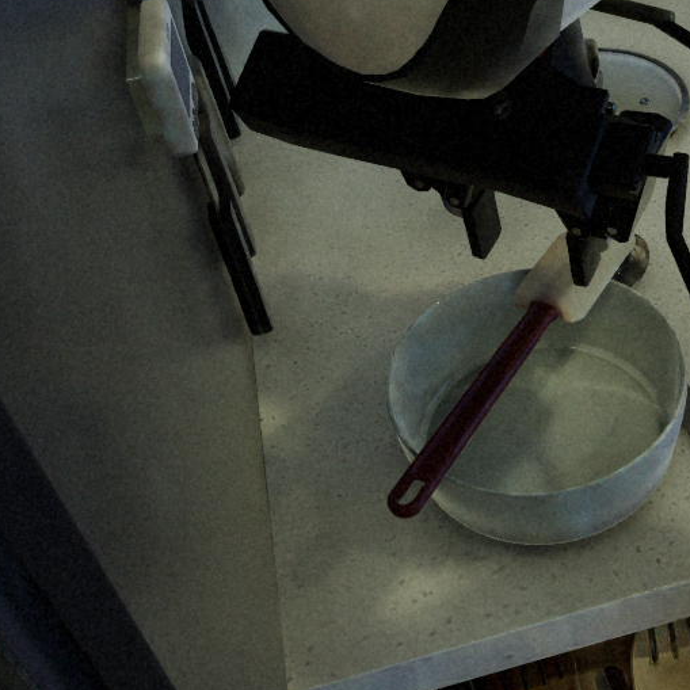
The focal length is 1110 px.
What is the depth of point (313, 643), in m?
0.607
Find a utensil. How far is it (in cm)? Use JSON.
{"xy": [534, 294], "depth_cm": 68.0}
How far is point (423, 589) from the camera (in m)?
0.623
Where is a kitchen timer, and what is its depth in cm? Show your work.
Pixel: (174, 118)
Edge pixels: (142, 2), (193, 153)
Apparent size = sqrt((193 - 142)^2 + (153 - 2)^2) = 159 px
Real size ≈ 8.7 cm
Depth = focal length * real size / apparent size = 1110 * 8.7 / 159 = 60.7 cm
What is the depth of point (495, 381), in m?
0.635
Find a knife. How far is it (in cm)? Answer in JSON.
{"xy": [229, 244], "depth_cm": 71.4}
